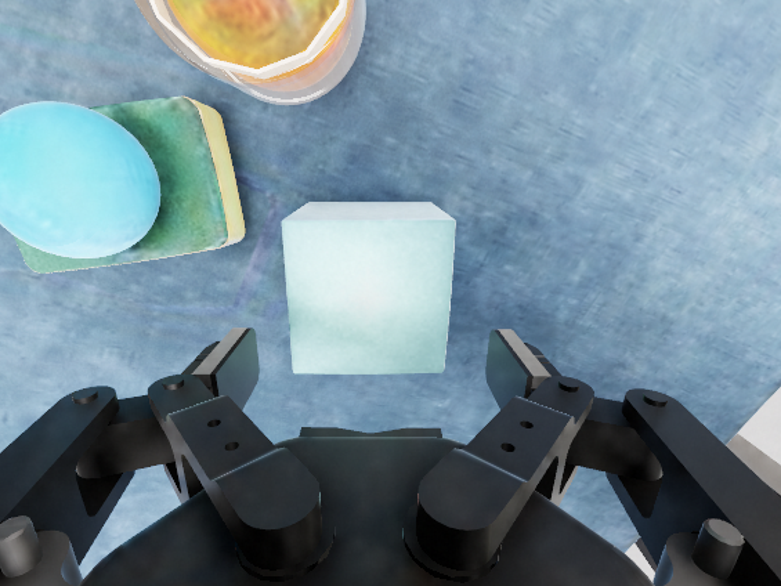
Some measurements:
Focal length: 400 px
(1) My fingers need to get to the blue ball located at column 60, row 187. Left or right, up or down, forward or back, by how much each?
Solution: The TCP reaches the blue ball located at column 60, row 187 after a tool-frame translation of 0.110 m left, 0.058 m up and 0.008 m forward.
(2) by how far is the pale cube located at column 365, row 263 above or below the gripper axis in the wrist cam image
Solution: In the wrist view, the vertical jog that puts the tool tip in line with the pale cube located at column 365, row 263 is 0.027 m up.
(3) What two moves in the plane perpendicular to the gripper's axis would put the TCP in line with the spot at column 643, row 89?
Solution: To face the spot at column 643, row 89 head-on, the hand should translate 0.141 m right and 0.103 m up.
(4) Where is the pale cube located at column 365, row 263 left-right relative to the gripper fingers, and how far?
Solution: The sideways correction needed to align the end effector with the pale cube located at column 365, row 263 is 0.003 m left.
